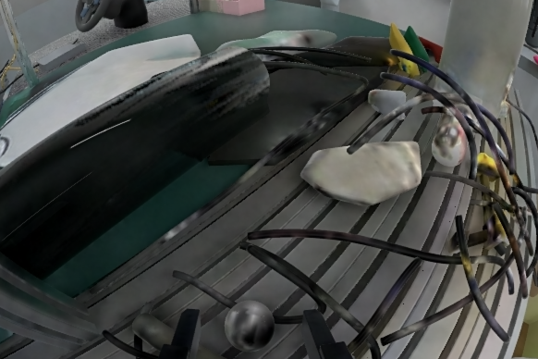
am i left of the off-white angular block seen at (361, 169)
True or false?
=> True.
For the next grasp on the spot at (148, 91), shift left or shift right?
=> left
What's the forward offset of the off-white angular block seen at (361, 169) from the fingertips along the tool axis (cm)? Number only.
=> 7
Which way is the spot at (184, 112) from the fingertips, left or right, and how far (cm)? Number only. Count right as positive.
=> -4
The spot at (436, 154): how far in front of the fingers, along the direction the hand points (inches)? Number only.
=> 3
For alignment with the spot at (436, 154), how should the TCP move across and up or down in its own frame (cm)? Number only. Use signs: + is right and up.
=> [19, 9]
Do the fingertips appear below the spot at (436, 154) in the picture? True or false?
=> True.
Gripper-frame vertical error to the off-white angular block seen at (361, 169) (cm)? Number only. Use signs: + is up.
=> 8
